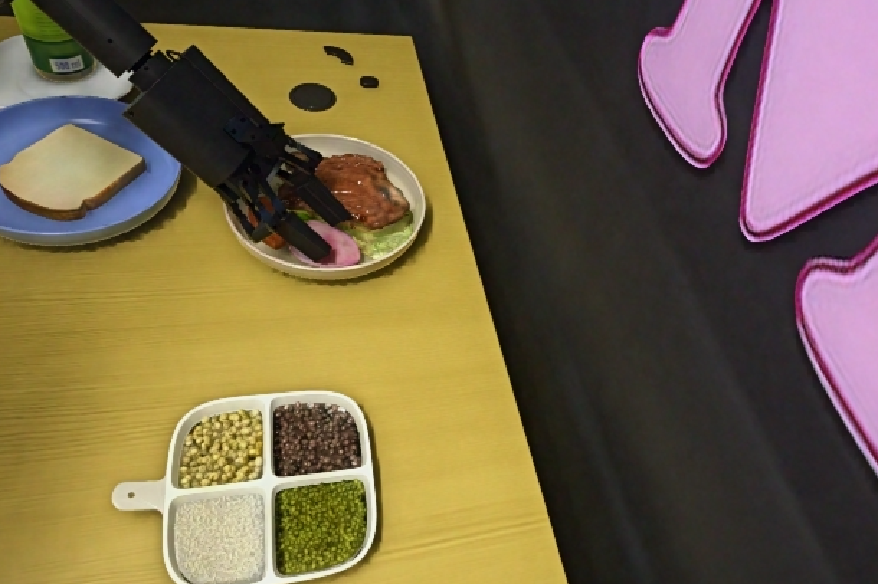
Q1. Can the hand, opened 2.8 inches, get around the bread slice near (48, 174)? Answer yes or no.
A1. No.

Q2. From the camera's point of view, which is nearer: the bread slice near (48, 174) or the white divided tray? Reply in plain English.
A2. Of the bread slice near (48, 174) and the white divided tray, the camera is closer to the white divided tray.

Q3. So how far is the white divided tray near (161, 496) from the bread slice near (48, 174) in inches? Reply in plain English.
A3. The 3D distance between the white divided tray near (161, 496) and the bread slice near (48, 174) comes to 15.0 inches.

